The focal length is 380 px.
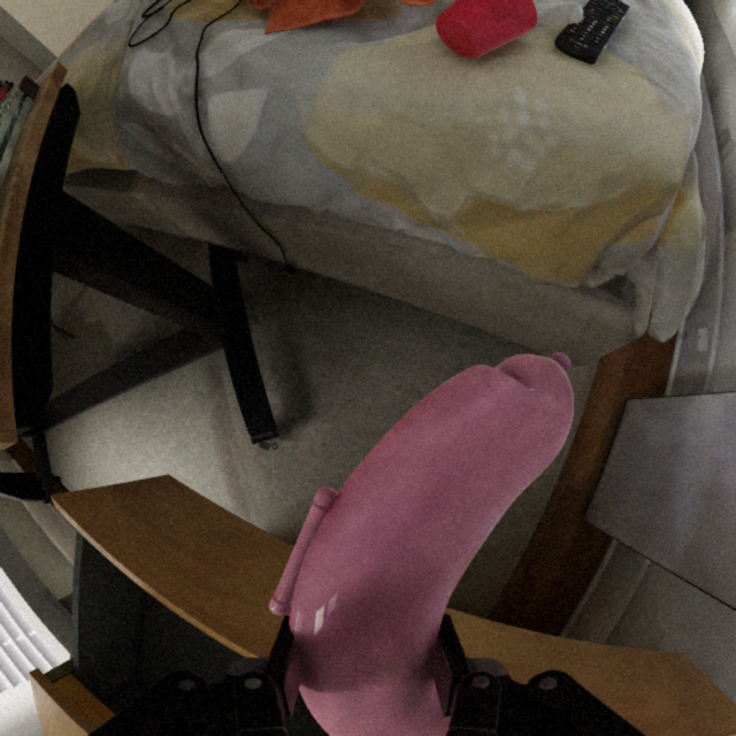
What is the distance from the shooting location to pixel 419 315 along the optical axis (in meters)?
0.949

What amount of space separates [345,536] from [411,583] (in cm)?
2.4

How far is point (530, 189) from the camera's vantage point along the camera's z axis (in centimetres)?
33.4

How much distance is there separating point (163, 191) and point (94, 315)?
0.758 meters

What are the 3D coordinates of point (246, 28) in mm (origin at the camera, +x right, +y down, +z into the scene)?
(-165, -462, 344)

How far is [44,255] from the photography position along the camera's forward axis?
324 millimetres

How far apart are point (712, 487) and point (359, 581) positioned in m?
0.694

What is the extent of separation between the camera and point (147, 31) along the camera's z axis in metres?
0.390

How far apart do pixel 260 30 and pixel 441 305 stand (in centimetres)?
55.5

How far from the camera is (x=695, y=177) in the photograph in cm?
32.2

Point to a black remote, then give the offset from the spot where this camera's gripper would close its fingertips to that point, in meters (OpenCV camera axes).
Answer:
(579,44), offset (0.221, -0.441, 0.122)

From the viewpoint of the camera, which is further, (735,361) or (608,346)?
(735,361)

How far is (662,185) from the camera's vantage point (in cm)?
25.7

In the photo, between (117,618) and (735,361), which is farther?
(735,361)

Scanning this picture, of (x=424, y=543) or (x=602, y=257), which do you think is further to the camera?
(x=602, y=257)

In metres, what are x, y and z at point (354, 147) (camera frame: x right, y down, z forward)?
(-0.015, -0.243, 0.367)

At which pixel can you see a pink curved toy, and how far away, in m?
(389, 579), 0.095 m

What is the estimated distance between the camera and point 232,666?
86mm

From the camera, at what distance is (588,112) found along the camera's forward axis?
25.4 centimetres
